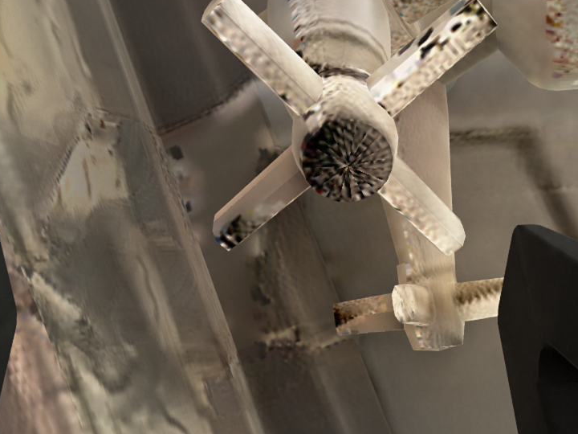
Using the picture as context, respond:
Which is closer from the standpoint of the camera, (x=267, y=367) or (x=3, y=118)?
(x=3, y=118)

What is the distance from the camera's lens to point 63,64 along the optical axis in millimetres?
233

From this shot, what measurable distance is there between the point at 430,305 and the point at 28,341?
0.096 m

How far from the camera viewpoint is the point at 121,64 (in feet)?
0.877

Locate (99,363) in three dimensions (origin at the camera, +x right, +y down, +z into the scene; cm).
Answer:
(-4.5, 3.5, 18.0)

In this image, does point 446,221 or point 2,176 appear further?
point 2,176

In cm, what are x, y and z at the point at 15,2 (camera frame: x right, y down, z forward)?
(-7.9, -6.1, 22.0)

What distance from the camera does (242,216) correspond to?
122 mm

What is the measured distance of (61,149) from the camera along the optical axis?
20.8 centimetres

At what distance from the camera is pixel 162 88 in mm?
277

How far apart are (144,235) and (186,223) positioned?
28mm

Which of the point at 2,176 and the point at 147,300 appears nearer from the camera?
the point at 2,176

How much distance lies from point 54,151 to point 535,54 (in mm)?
126

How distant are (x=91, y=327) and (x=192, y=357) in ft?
0.166

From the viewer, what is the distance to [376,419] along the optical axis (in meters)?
0.244

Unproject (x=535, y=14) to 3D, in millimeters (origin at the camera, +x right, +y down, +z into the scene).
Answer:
(58, -47, 180)

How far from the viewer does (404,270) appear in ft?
0.664

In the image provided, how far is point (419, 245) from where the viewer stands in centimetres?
19.9

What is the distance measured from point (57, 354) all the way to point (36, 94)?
7.7 centimetres

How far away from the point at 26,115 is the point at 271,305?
0.334 ft

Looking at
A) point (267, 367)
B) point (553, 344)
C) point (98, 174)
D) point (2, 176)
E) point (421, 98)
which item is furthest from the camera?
point (267, 367)

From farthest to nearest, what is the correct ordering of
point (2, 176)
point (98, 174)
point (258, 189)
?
point (98, 174), point (2, 176), point (258, 189)

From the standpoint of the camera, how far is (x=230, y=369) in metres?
0.243
